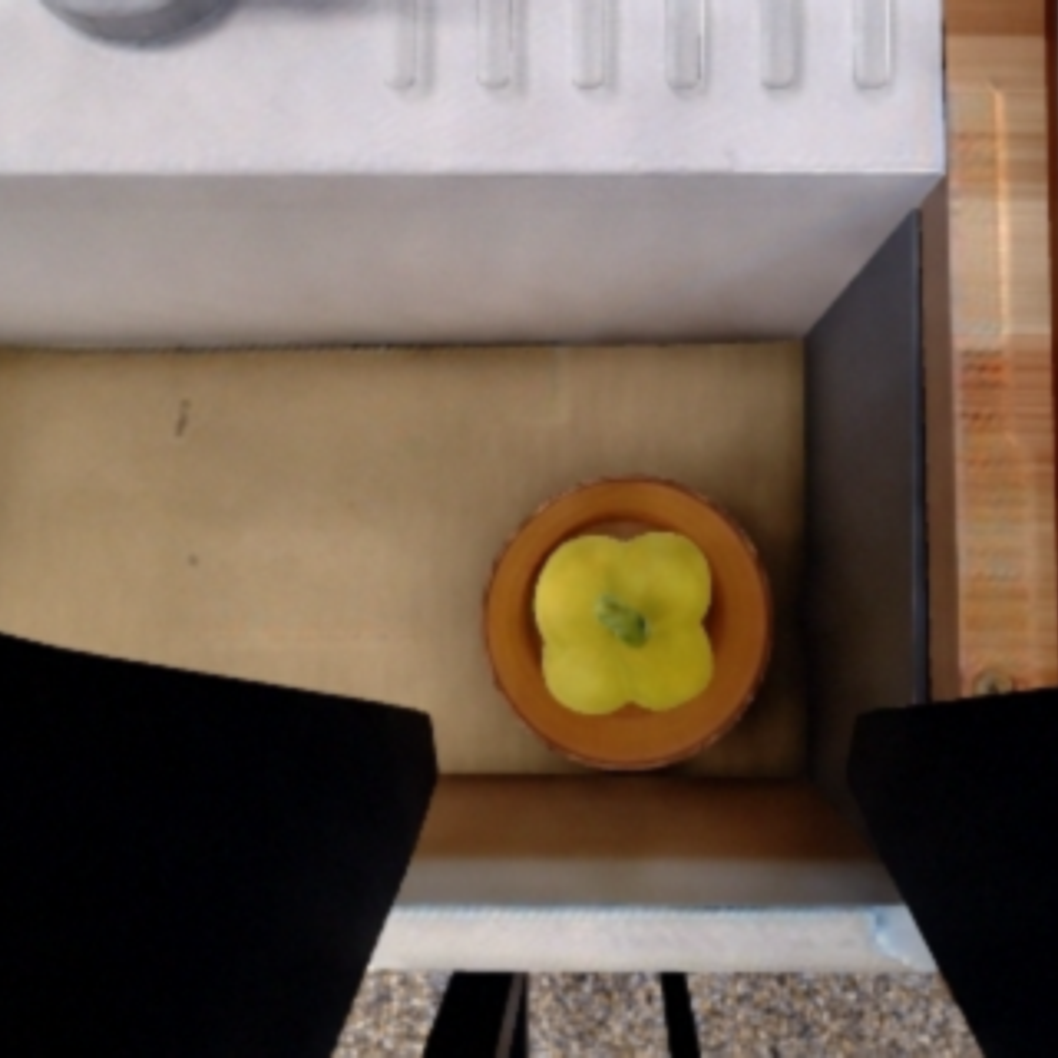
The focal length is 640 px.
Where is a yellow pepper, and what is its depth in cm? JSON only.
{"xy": [636, 652], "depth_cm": 14.6}
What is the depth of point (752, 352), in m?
0.216
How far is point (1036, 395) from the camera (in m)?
0.123
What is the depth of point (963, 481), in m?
0.122
